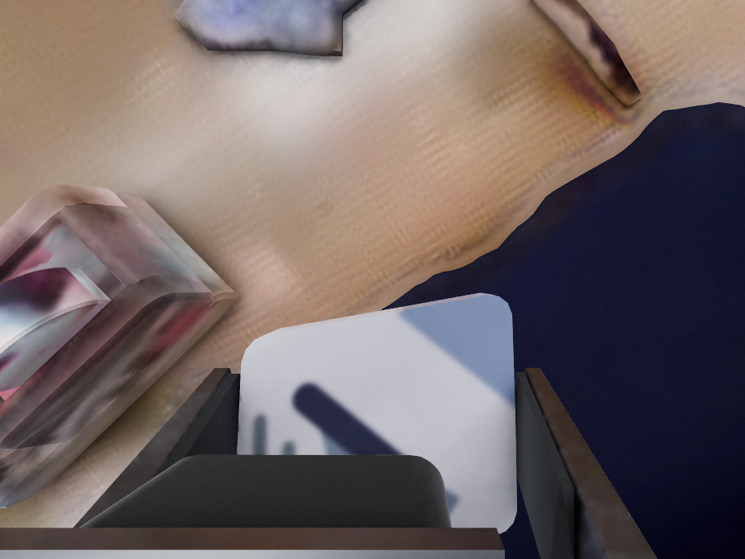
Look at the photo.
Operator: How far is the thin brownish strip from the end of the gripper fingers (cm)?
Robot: 18.4
